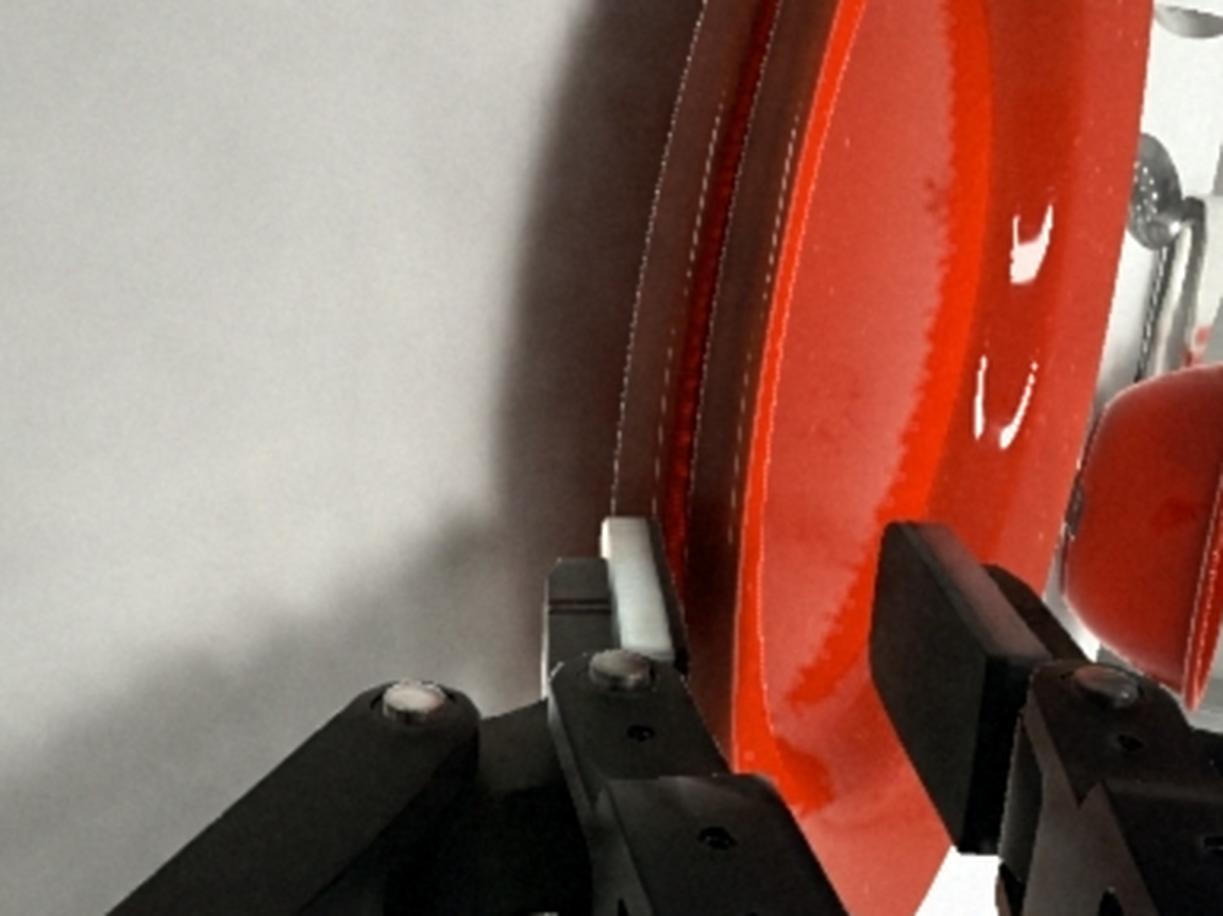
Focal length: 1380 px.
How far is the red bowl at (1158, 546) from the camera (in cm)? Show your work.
Actual size ≈ 13.1 cm
Edges: (1125, 662), (1190, 368)
Size in pixels = √((1190 − 1125)² + (662 − 368)²) = 301 px
Distance = focal length × actual size ÷ size in pixels = 1380 × 13.1 ÷ 301 = 60.1 cm
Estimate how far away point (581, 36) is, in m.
0.179
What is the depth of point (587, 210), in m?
0.189
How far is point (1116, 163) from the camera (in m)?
0.349
